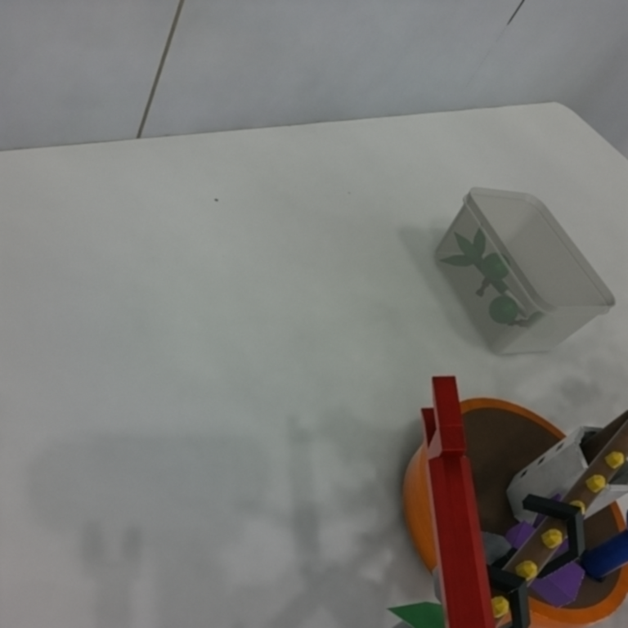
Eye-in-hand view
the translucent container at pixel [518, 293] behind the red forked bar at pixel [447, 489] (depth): 291 millimetres
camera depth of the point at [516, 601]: 226 millimetres
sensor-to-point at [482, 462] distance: 384 millimetres
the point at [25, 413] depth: 327 millimetres
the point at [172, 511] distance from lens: 327 millimetres
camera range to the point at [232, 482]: 351 millimetres
